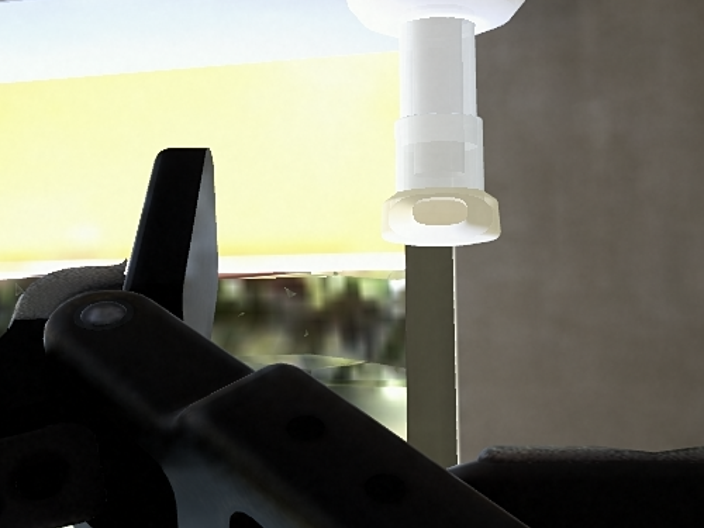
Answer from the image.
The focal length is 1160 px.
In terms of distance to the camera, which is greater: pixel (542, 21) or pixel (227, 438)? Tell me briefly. Pixel (542, 21).
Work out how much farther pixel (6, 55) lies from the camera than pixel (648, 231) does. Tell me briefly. 94 millimetres more distance.
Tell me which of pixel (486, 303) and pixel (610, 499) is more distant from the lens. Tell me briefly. That's pixel (486, 303).
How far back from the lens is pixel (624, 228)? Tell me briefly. Maybe 319 millimetres.
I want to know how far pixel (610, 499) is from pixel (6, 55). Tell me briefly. Estimated: 360 millimetres.
